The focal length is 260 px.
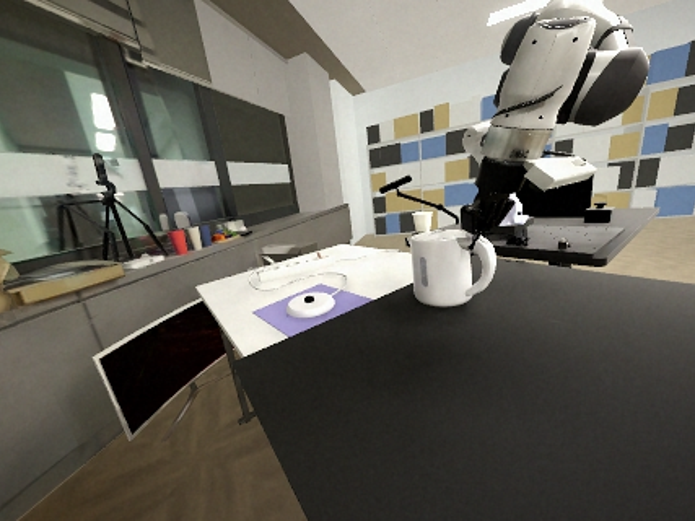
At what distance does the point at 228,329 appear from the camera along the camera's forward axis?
2.067 ft

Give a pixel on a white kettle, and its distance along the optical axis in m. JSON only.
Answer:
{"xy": [451, 284], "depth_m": 0.596}

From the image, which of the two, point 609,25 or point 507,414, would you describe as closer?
point 507,414

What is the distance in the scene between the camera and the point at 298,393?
15.44 inches

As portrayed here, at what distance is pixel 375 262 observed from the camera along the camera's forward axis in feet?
3.48

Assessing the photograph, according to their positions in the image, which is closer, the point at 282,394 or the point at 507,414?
the point at 507,414

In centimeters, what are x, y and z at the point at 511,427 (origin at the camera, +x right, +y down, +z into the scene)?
(18.7, 19.6, 32.3)

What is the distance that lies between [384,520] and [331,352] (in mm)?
265

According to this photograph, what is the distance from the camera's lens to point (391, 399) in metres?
0.37

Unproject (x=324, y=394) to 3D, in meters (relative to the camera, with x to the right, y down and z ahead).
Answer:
(-0.040, 0.205, 0.387)

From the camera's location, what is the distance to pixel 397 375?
1.372 feet

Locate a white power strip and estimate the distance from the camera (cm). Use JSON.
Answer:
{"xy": [310, 262], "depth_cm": 103.3}

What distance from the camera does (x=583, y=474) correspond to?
0.27 metres

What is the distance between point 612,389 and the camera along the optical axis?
1.215 feet

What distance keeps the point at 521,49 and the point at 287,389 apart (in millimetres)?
615

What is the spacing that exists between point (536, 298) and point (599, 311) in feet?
0.32

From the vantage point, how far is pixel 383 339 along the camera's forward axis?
0.52 m

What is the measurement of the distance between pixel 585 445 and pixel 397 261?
0.78 m

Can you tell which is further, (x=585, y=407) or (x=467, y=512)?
(x=585, y=407)

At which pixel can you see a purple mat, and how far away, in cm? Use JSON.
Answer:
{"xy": [284, 321], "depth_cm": 64.2}
